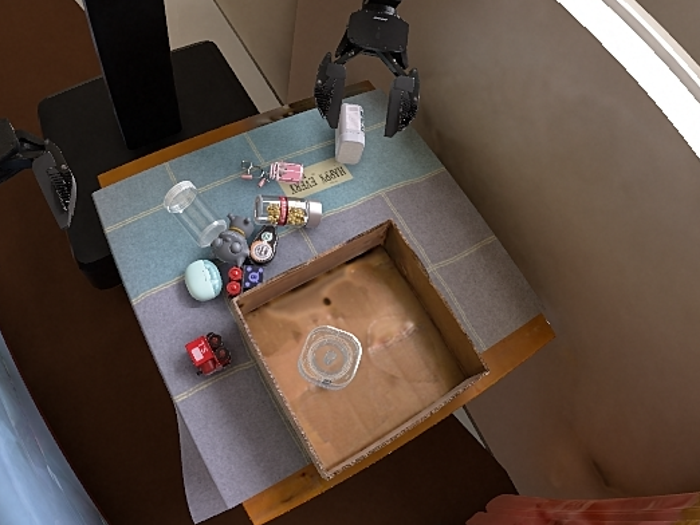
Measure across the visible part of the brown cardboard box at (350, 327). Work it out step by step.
True size ≈ 25.2 cm
Opposite edges: (311, 258), (409, 429)
Size in pixels = √((409 - 311)² + (429 - 258)²) = 197 px
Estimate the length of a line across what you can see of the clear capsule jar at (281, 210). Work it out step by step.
True size ≈ 7.9 cm
Opposite edges: (253, 209), (308, 212)
Size in pixels = √((308 - 253)² + (212 - 209)²) = 55 px
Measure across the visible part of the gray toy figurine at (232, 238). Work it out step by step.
True size ≈ 7.0 cm
Opposite edges: (226, 262), (239, 215)
Size in pixels = √((239 - 226)² + (262 - 215)²) = 49 px
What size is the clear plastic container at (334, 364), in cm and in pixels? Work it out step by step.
True size ≈ 7.7 cm
Opposite edges: (320, 386), (339, 329)
Size in pixels = √((339 - 320)² + (386 - 329)²) = 60 px
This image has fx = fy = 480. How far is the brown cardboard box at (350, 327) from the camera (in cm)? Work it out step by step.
Distance = focal length · true size / size in pixels = 480 · 25.2 / 197 = 61.4 cm
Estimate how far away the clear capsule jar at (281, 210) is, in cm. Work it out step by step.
Distance = focal length · true size / size in pixels = 480 · 7.9 / 55 = 68.9 cm
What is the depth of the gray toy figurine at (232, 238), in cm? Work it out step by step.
Distance = focal length · true size / size in pixels = 480 · 7.0 / 49 = 68.6 cm
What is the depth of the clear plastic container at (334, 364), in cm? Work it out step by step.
Distance = focal length · true size / size in pixels = 480 · 7.7 / 60 = 61.6 cm
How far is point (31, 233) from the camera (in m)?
1.240
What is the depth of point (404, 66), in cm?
60.3
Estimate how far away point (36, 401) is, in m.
1.040
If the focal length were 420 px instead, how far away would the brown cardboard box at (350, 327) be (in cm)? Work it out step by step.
Distance = focal length · true size / size in pixels = 420 · 25.2 / 197 = 53.7 cm
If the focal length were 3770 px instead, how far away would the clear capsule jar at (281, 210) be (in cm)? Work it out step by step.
Distance = focal length · true size / size in pixels = 3770 · 7.9 / 55 = 541.5 cm
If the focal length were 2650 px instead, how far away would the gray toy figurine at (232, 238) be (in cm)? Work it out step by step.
Distance = focal length · true size / size in pixels = 2650 · 7.0 / 49 = 378.6 cm
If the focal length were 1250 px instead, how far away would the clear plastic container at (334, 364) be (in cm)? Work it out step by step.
Distance = focal length · true size / size in pixels = 1250 · 7.7 / 60 = 160.4 cm
